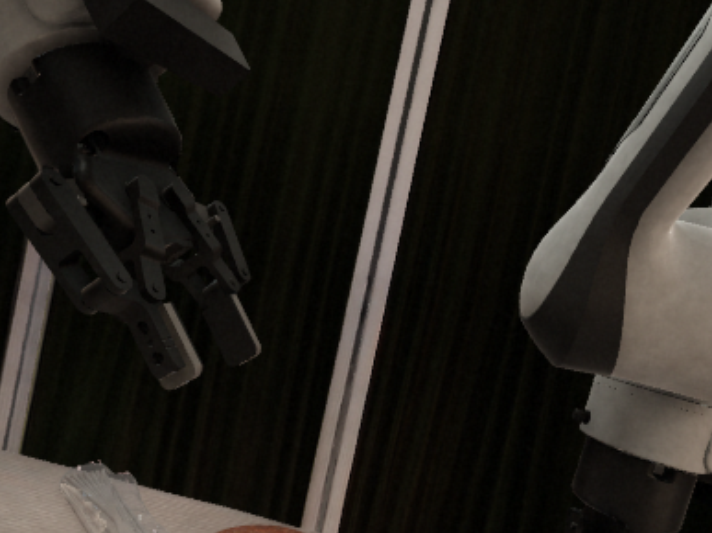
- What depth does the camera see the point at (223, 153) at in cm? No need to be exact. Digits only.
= 85
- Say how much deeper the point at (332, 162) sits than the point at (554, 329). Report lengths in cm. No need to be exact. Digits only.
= 55
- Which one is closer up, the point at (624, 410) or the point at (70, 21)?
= point at (70, 21)
